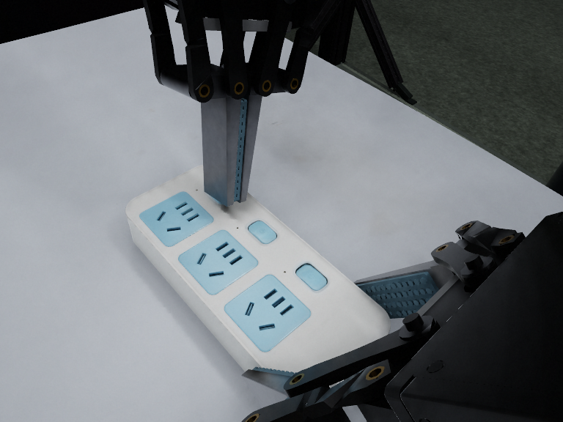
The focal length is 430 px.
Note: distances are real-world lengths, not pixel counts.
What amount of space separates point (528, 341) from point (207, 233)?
0.193 m

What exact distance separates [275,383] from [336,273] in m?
0.084

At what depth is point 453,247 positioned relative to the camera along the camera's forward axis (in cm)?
18.5

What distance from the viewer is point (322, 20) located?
1.518 metres

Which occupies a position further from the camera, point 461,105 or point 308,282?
point 461,105

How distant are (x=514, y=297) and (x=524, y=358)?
2.8 cm

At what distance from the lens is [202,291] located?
0.754ft

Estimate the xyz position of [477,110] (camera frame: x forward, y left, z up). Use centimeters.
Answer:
(159.0, -71.7, 36.6)

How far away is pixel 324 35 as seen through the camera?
5.459ft

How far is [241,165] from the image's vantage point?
244 mm

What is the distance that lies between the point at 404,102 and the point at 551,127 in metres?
0.529

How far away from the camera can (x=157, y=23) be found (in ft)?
0.666

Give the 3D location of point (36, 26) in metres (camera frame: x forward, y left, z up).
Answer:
(1.292, 0.728, 0.548)

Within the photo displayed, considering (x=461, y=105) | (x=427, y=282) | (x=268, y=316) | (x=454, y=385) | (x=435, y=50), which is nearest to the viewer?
(x=454, y=385)

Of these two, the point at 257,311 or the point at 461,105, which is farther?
the point at 461,105

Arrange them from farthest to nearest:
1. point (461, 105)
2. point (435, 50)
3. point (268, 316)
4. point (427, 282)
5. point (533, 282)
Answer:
point (435, 50), point (461, 105), point (268, 316), point (427, 282), point (533, 282)

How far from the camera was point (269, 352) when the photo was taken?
0.210 metres

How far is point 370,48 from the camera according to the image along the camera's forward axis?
6.138ft

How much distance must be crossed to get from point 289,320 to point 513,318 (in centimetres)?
13.4

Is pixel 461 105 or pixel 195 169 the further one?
pixel 461 105

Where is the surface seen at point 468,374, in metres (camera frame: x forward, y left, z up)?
(0.090, -0.039, -0.034)

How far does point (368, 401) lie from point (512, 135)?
1.614 meters

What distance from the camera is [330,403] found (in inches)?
4.82
